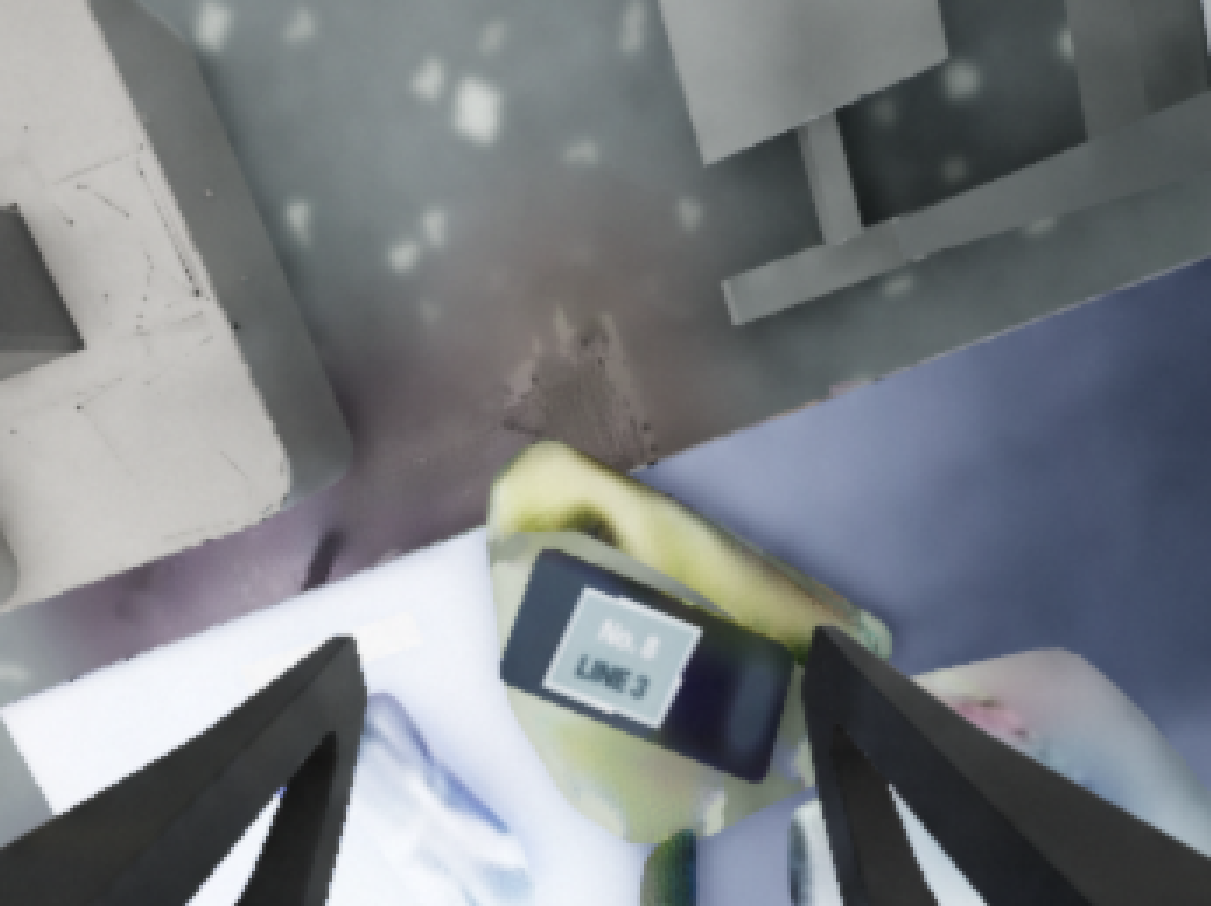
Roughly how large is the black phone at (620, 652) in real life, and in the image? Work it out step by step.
True size ≈ 14.4 cm
Edge pixels: (518, 611), (780, 716)
Size in the image = sqrt((780 - 518)^2 + (716 - 611)^2) = 282 px
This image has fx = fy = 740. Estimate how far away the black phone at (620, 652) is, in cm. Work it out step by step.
Distance from the camera = focal length * true size / size in the image = 740 * 14.4 / 282 = 37.8 cm
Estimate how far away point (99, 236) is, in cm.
60.8
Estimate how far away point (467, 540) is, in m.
0.388
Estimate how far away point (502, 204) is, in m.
0.817
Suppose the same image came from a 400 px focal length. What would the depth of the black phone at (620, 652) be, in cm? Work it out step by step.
Distance from the camera = focal length * true size / size in the image = 400 * 14.4 / 282 = 20.4 cm
